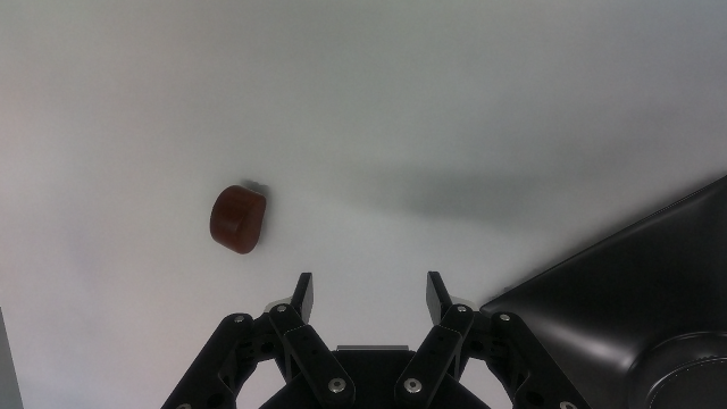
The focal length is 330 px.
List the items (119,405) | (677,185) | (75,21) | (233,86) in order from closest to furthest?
(677,185) → (233,86) → (75,21) → (119,405)

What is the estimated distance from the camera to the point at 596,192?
9.72 inches

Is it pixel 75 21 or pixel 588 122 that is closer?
pixel 588 122

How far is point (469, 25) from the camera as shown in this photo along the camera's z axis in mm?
246

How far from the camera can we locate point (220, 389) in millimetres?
116

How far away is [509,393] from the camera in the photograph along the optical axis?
0.142 m

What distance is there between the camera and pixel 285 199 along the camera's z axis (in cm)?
32.3

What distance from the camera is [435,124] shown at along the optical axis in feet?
0.880

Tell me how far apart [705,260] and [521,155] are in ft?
0.419

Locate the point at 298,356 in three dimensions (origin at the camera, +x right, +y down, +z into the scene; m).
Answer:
(-0.025, 0.057, 0.126)

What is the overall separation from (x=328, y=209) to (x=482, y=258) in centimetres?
14.2

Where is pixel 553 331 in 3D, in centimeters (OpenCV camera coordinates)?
(14.1, 9.4, 24.8)

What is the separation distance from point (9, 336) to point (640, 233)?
2.667ft

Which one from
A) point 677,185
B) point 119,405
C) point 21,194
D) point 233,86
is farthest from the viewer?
point 119,405

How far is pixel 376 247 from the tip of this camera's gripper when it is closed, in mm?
95

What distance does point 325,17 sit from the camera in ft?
0.898

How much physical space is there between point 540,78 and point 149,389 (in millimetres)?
574

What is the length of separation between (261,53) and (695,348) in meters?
0.374

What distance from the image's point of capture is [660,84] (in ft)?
0.729

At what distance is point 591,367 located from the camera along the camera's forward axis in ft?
0.770

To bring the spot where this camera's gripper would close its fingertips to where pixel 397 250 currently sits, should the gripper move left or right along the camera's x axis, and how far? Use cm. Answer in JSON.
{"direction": "right", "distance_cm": 2.6}

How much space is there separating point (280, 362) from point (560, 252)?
225mm

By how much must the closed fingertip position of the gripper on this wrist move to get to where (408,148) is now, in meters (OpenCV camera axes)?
(0.034, -0.094, 0.065)

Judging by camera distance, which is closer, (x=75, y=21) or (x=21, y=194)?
(x=75, y=21)

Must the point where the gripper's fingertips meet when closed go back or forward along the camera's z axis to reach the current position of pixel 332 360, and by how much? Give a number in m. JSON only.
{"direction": "back", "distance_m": 0.091}

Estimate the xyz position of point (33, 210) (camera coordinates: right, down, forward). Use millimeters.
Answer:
(-427, 8, 433)

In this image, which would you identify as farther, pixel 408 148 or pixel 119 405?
pixel 119 405
